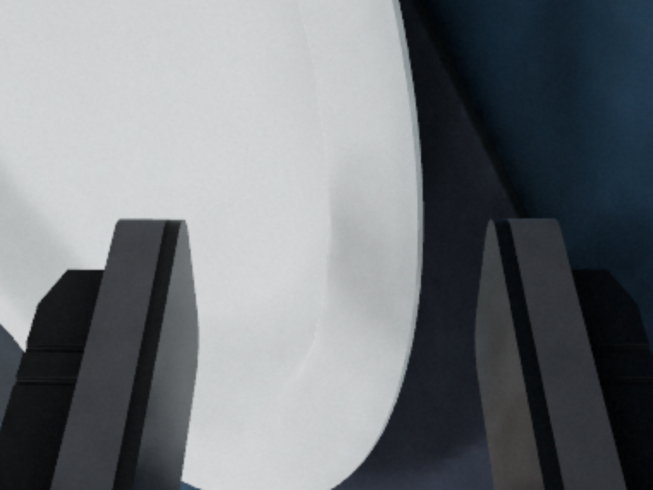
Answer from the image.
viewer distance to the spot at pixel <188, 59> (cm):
16.6
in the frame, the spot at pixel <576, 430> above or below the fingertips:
below
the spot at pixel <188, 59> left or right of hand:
left
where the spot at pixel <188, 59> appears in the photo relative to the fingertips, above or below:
above
